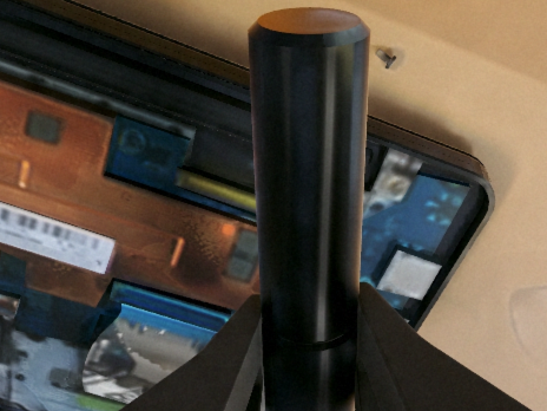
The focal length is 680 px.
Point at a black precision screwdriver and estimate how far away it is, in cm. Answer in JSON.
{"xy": [312, 210], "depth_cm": 10.5}
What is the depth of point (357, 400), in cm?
12.6
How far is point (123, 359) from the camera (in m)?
0.202
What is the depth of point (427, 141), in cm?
17.8
